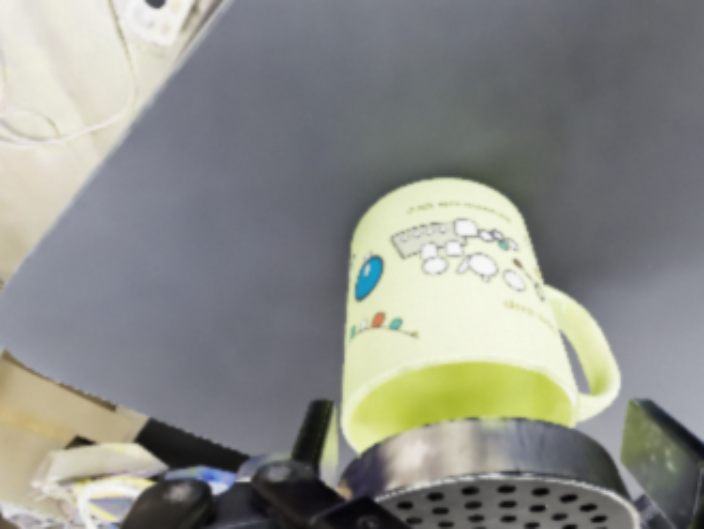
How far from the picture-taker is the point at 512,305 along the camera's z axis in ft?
0.57

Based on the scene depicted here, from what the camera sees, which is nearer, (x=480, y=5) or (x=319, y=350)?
(x=480, y=5)

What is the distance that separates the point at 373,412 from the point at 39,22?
98.3 cm

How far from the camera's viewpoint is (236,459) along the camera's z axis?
1.15m

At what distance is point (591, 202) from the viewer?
0.23 meters

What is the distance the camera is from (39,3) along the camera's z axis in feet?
2.99

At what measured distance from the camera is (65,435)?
125.5cm

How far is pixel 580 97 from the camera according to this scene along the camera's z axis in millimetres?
197

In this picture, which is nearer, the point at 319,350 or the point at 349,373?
the point at 349,373

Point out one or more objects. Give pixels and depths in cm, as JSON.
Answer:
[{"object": "yellow green mug", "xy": [467, 290], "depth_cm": 17.4}]

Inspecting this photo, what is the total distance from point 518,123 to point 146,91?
3.060 ft

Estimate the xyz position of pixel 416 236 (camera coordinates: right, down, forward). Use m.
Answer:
(0.026, -0.010, 0.200)

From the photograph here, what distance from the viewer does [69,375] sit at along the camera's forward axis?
1.088ft

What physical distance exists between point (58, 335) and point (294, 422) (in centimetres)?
15.3

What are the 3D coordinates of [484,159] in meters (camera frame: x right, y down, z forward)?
(0.056, -0.043, 0.218)

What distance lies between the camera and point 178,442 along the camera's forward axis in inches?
43.24

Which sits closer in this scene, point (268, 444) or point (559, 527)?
point (559, 527)

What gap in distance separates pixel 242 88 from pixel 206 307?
12.6 cm
